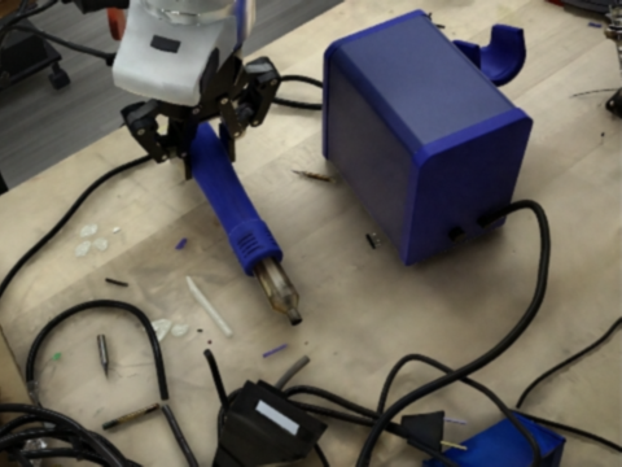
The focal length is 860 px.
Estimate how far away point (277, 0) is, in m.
2.458
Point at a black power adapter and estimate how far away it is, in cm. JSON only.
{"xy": [255, 413], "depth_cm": 61.9}
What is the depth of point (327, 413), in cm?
65.1
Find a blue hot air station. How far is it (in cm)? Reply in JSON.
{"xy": [446, 143], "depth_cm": 63.4}
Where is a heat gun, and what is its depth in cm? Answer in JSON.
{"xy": [236, 206], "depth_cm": 74.2}
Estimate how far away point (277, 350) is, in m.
0.700
